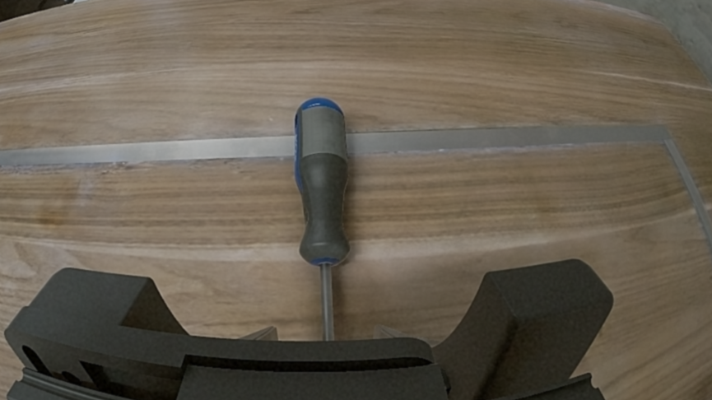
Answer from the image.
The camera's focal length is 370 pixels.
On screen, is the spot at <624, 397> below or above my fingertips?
The spot at <624, 397> appears below the fingertips in the image.
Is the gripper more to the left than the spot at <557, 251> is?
Yes.
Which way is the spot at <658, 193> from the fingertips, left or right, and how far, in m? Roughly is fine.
About 0.30 metres right, I think.
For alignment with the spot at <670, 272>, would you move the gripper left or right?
Right, that's it.
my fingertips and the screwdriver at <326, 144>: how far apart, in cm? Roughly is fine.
Around 11 centimetres to the screwdriver at <326, 144>.
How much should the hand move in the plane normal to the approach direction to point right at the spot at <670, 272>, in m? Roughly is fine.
It's 0.27 metres right and 0.03 metres down.
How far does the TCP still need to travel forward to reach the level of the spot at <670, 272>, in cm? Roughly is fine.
3 centimetres along the approach axis.
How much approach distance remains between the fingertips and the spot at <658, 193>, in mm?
Something like 94 millimetres.
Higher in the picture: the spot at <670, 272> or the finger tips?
The spot at <670, 272> is higher in the picture.
